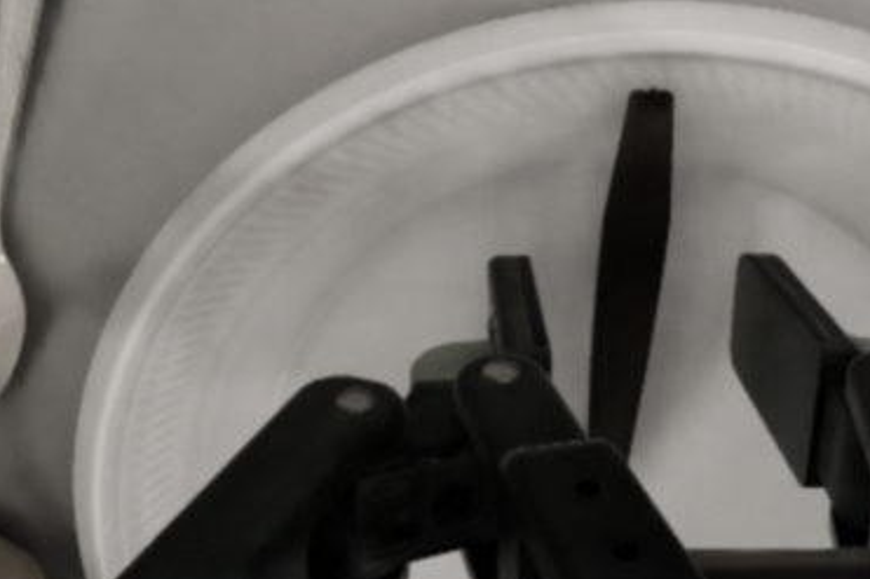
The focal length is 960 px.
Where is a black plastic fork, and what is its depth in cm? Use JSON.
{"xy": [634, 174], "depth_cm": 17.0}
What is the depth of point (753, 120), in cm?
17.2
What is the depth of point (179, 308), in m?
0.181
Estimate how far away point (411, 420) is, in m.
0.122
